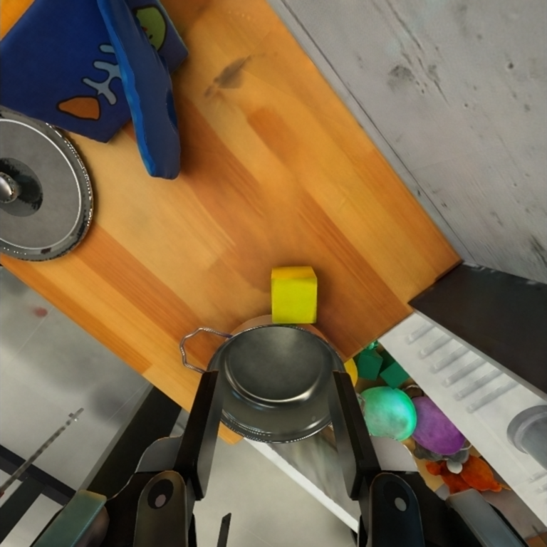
Comparing the spot at column 290, row 350 and the yellow block @ column 288, row 285, the more distant object is the spot at column 290, row 350.
Of the spot at column 249, row 84 and the spot at column 432, row 340, the camera is closer to the spot at column 249, row 84.
The estimated distance from the yellow block @ column 288, row 285 to the spot at column 432, row 340 is 13.2 cm.
The distance from the camera to the spot at column 253, row 423 is 19.2 cm.
In camera coordinates, the spot at column 428, row 431 has a depth of 28.3 cm.
Taking depth into account, the spot at column 253, row 423 and the spot at column 290, row 350 are 6.3 cm apart.
The camera sees the spot at column 200, row 434 at a depth of 8.2 cm.
The z-distance from the camera to the spot at column 511, row 444 is 22.2 cm.
